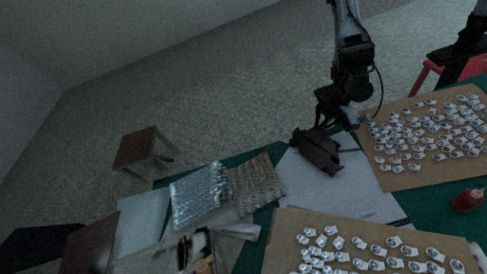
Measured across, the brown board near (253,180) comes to 0.170 metres.
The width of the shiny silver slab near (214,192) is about 0.249 metres.
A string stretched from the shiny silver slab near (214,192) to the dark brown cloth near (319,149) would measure 0.405 metres.
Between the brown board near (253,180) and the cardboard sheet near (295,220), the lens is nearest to the cardboard sheet.
